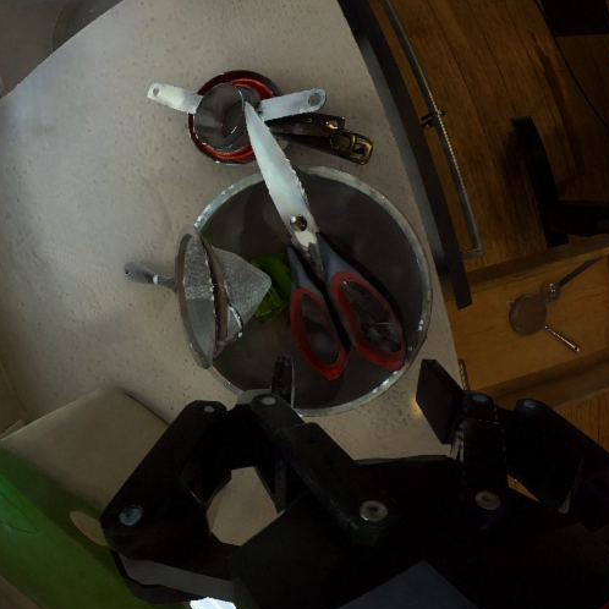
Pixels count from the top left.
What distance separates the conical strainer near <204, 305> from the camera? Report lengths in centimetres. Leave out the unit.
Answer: 30.0
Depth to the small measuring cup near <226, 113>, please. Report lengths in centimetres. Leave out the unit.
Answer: 31.0
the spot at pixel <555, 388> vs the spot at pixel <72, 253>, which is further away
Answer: spot at pixel <555, 388>
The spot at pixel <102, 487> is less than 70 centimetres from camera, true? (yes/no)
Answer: yes
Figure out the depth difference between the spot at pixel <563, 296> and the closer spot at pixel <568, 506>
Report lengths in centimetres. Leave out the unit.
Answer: 52.3
